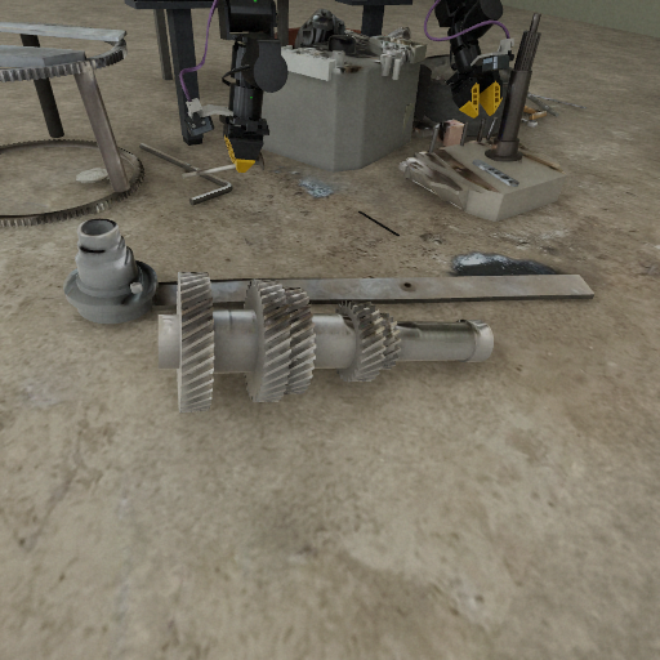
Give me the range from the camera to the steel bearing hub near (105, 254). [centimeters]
67 centimetres.
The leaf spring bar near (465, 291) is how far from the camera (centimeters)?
83 centimetres.
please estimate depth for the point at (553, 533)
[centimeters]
52 centimetres.
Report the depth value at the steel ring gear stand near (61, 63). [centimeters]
82 centimetres.
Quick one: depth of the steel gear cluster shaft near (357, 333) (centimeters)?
59 centimetres.
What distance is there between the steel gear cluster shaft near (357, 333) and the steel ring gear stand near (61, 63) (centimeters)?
69 centimetres.
